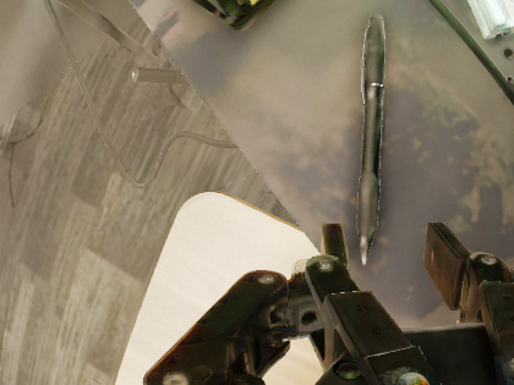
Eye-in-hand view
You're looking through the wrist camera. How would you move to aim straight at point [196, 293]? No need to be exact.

15 cm to the left and 14 cm down, then it's aligned.

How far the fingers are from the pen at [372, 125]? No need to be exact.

Estimated at 7 cm.

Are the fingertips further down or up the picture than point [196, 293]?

The fingertips are further up in the picture.

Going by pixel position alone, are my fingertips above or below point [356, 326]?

The fingertips appear above point [356, 326] in the photo.

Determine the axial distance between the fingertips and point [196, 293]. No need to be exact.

18 cm along the approach axis.

